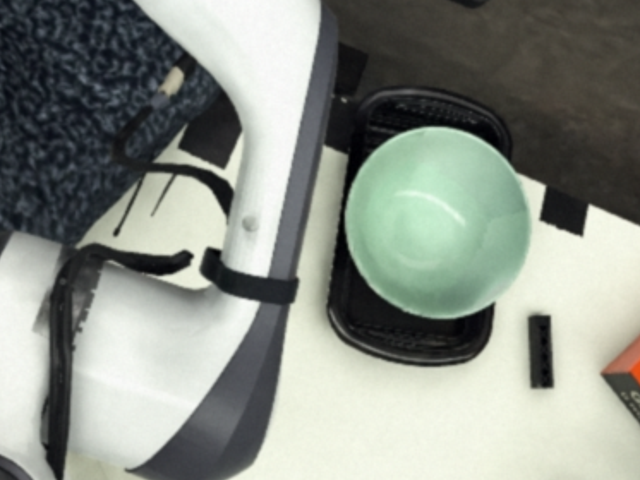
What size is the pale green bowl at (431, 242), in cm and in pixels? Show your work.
Real span: about 16.7 cm
Opposite edges: (370, 156), (505, 291)
Apparent span = sqrt((505 - 370)^2 + (291 - 156)^2) = 191 px
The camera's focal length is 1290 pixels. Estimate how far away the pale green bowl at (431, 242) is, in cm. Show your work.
Distance from the camera = focal length * real span / apparent span = 1290 * 16.7 / 191 = 112.8 cm
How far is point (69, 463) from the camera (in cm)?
74.4
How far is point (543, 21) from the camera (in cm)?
213.3
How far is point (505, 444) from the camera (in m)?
1.177
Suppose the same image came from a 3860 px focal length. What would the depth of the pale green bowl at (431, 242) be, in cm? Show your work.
Distance from the camera = focal length * real span / apparent span = 3860 * 16.7 / 191 = 337.5 cm
